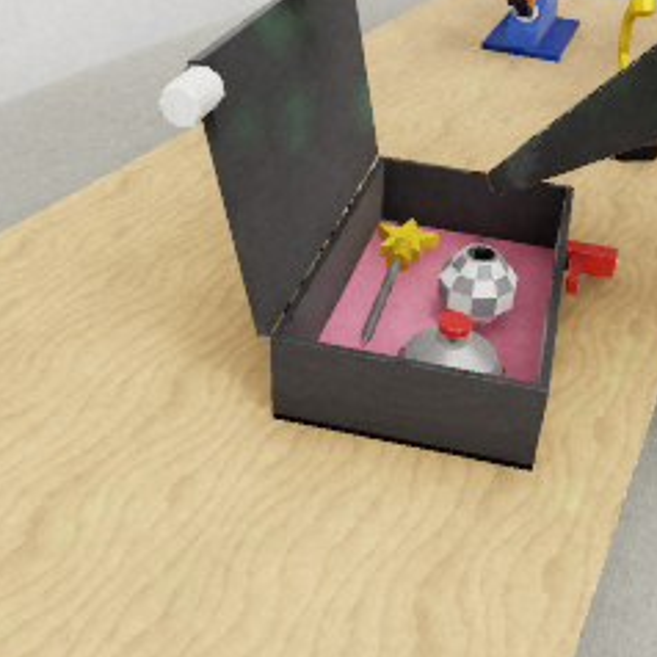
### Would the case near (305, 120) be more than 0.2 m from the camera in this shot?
Yes.

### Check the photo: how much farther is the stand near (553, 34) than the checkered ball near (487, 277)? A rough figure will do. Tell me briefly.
The stand near (553, 34) sits 0.30 m further back.

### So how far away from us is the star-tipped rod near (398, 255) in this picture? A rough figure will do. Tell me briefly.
Somewhere near 0.34 m.

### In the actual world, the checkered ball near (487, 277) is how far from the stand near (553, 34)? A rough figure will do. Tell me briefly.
It's about 0.38 m.

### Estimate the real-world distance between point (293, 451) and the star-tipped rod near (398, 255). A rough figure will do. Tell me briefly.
Somewhere around 0.10 m.

